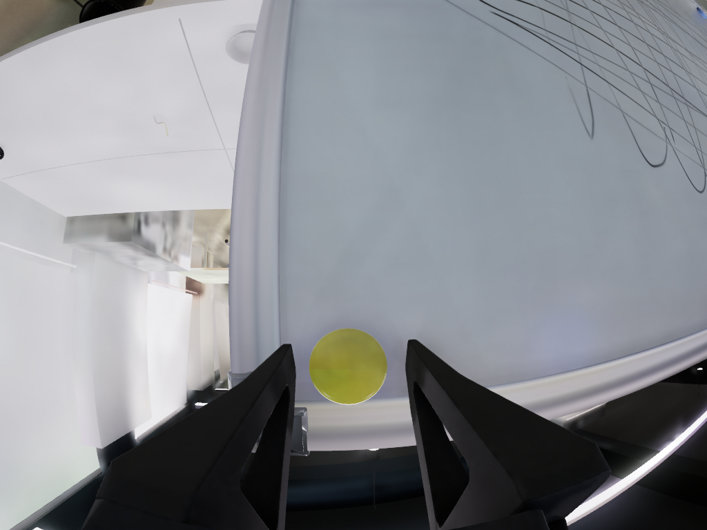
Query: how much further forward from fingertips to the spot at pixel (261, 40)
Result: 3.3 inches.
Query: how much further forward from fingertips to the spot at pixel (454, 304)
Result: 0.5 inches.
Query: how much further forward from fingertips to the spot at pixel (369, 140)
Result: 2.1 inches.
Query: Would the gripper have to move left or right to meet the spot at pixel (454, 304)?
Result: Right.
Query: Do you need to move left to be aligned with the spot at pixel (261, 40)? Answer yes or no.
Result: Yes.
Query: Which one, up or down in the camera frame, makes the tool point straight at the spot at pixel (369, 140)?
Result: Up.
